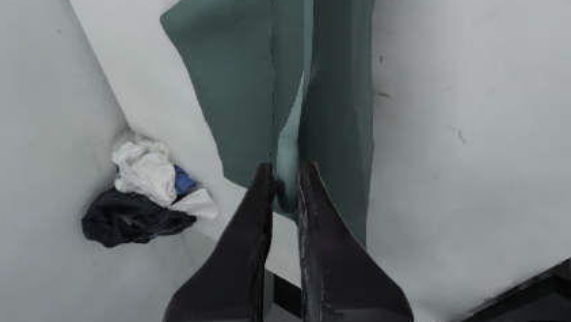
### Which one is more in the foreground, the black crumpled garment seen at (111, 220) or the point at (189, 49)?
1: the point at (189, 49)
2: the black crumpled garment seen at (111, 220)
1

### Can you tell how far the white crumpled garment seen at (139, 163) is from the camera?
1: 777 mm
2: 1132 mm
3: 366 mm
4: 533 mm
1

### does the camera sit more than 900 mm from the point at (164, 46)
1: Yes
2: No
2

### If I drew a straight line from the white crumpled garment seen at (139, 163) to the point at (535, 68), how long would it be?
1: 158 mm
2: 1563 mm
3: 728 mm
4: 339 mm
3

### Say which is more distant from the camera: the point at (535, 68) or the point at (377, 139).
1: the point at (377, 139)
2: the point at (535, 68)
1

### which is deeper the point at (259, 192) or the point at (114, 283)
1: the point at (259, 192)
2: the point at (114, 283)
2

